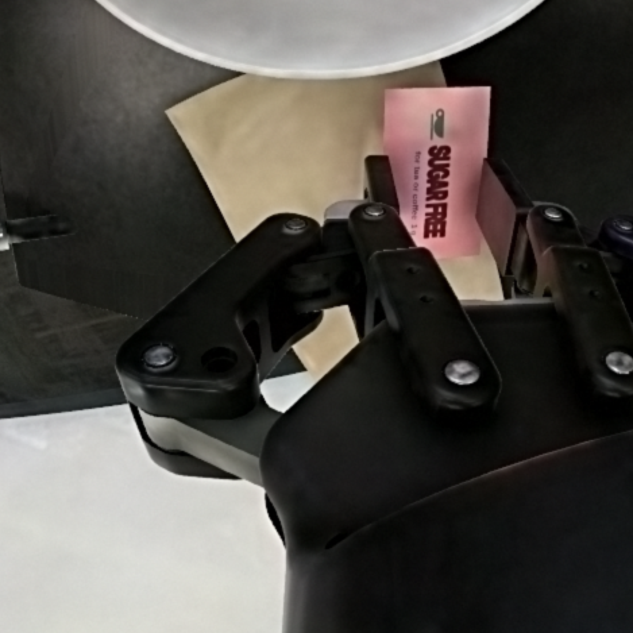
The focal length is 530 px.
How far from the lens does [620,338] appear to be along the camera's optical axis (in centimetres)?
7.7

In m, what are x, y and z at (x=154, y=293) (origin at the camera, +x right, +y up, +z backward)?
(-0.081, 0.009, -0.257)

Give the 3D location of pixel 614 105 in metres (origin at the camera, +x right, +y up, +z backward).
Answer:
(0.126, 0.084, -0.185)

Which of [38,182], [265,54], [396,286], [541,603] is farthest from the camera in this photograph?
[38,182]

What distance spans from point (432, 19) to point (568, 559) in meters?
0.143

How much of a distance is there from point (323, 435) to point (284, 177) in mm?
156

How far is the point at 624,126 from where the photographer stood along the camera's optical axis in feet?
0.623

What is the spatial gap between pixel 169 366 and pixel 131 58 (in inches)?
6.16

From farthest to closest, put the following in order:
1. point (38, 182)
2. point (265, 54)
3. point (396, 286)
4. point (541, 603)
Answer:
point (38, 182)
point (265, 54)
point (396, 286)
point (541, 603)

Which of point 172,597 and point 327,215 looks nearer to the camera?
point 327,215

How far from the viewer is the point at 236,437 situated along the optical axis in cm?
8.3

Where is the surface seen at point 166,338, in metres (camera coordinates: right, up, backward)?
(-0.025, -0.004, -0.088)

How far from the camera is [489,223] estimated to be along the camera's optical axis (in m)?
0.152

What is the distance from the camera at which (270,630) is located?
36.91 inches

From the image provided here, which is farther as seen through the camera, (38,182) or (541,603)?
(38,182)

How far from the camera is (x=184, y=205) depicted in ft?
0.739

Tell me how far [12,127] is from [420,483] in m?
0.229

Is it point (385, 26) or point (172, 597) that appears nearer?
point (385, 26)

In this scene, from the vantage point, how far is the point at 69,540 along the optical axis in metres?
1.271

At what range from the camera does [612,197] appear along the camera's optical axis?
21.2cm

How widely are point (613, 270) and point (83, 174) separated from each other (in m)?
0.212

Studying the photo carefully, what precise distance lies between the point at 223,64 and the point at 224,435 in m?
0.093

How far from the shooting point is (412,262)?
3.85 inches
